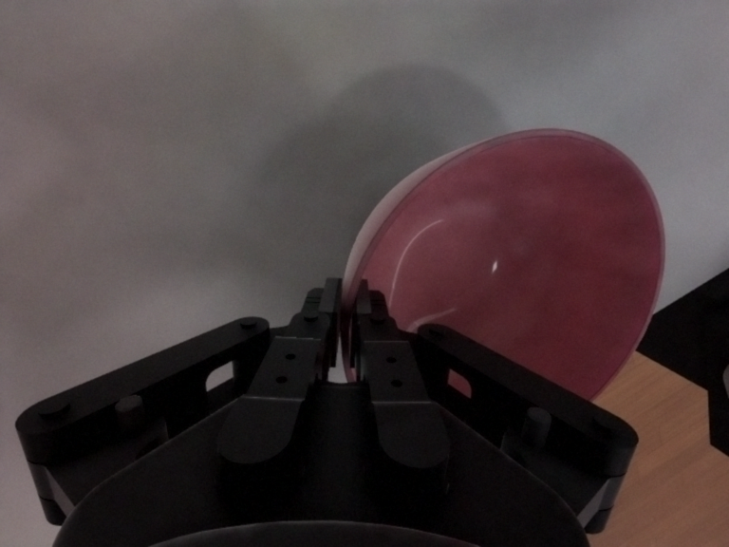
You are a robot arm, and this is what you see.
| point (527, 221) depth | 205 millimetres |
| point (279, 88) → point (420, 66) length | 80 millimetres |
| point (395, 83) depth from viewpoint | 206 millimetres |
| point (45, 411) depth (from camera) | 71 millimetres |
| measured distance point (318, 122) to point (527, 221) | 128 millimetres |
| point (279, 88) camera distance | 191 millimetres |
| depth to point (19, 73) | 162 millimetres |
